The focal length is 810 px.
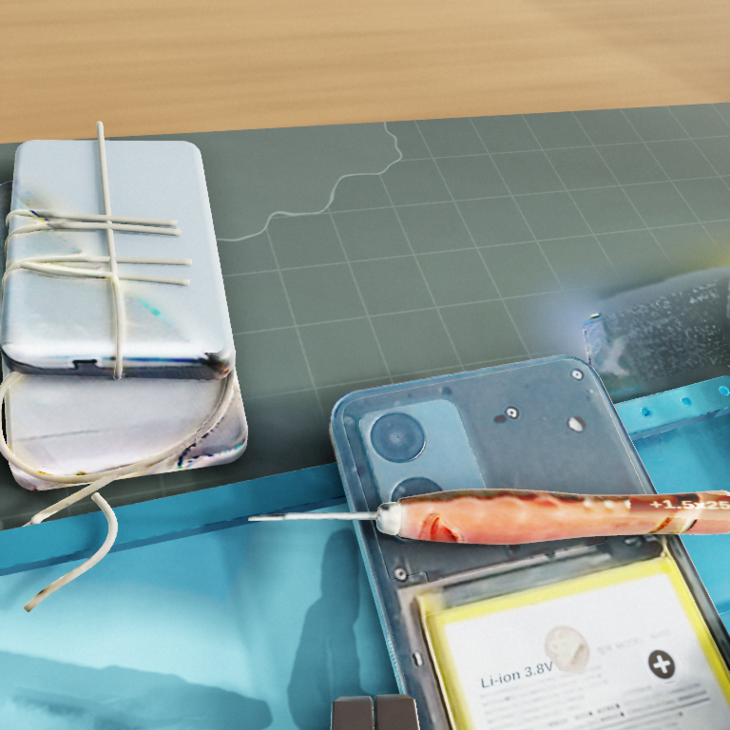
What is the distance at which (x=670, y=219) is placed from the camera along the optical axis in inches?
12.36

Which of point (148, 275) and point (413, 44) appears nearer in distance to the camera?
point (148, 275)

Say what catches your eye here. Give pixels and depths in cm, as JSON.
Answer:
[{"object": "orange screwdriver", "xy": [680, 516], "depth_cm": 18.9}, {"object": "pale lavender phone", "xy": [99, 432], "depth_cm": 21.1}, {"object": "pale blue phone", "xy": [83, 216], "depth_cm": 23.8}]

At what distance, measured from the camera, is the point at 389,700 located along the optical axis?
0.162 m

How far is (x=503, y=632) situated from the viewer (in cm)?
17.8

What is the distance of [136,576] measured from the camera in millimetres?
199

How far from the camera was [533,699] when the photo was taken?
171 millimetres

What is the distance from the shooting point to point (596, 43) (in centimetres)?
38.6

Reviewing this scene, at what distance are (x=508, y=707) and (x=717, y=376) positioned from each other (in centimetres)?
14.9

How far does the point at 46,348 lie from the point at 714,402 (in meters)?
0.198

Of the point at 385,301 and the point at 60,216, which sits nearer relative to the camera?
the point at 60,216

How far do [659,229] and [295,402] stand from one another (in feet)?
0.536

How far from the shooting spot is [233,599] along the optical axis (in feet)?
0.653

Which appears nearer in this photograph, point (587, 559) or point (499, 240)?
point (587, 559)

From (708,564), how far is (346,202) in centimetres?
16.7

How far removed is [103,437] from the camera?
0.211m

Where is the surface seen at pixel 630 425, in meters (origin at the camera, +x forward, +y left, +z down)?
(0.243, -0.080, 0.018)

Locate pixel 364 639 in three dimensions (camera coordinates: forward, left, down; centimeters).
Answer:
(19.8, 0.0, 6.7)
